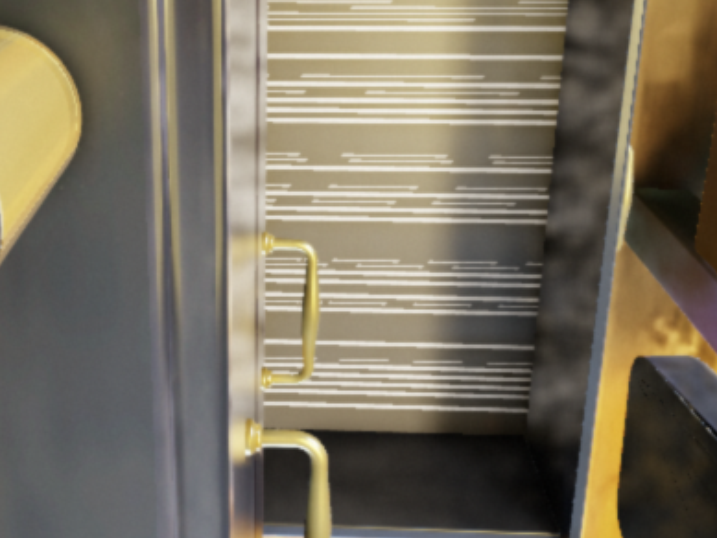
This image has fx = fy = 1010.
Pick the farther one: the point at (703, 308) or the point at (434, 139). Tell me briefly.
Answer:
The point at (703, 308) is the farther one.
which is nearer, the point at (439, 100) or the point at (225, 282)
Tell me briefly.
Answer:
It looks like the point at (225, 282) is nearer.
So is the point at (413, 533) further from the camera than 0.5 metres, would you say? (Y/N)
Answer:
Y
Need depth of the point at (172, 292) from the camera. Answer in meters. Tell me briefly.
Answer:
0.263 metres or so.
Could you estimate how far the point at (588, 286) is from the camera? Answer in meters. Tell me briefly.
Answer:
Close to 0.796 metres.
